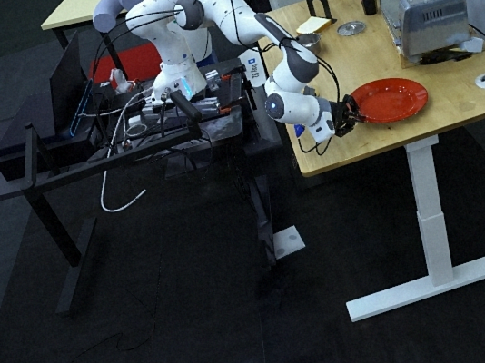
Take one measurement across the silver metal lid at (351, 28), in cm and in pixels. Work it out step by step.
Actual size ~ 11.5 cm
Edges: (337, 28), (364, 28)
Apparent size = 364 - 337 = 27 px
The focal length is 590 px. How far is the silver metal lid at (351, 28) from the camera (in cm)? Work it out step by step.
Distance from the camera = focal length * actual size / apparent size = 590 * 11.5 / 27 = 251.3 cm
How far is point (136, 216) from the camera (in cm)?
306.1
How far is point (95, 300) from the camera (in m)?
2.615
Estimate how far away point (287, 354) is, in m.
2.152
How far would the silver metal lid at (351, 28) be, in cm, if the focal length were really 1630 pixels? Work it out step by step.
Distance from the camera = focal length * actual size / apparent size = 1630 * 11.5 / 27 = 694.3 cm
